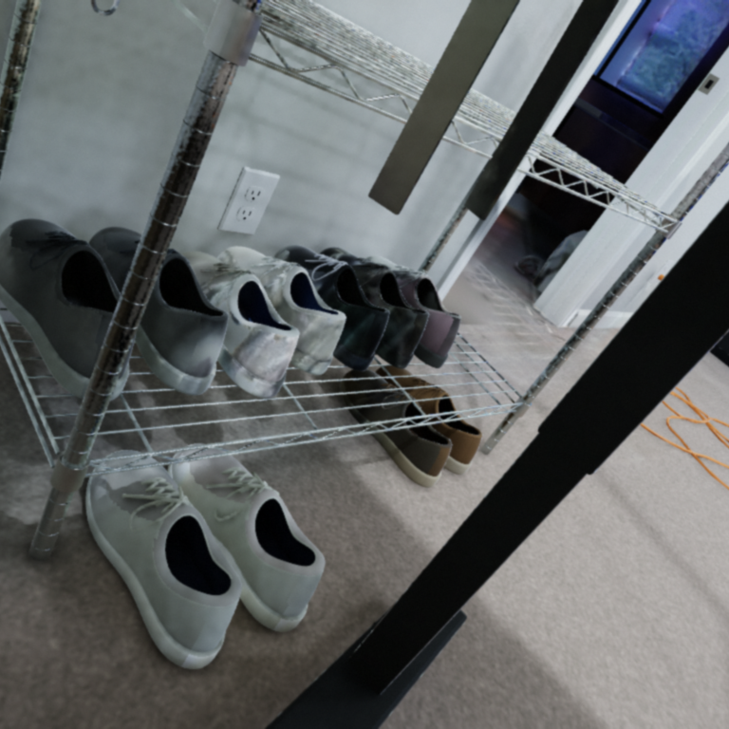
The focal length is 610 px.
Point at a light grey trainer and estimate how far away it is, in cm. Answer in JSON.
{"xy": [157, 535], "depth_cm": 65.3}
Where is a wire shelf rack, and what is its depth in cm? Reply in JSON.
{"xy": [176, 189], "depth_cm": 44.7}
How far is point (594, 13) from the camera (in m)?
0.323
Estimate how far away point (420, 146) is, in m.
0.285
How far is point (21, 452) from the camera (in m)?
0.751
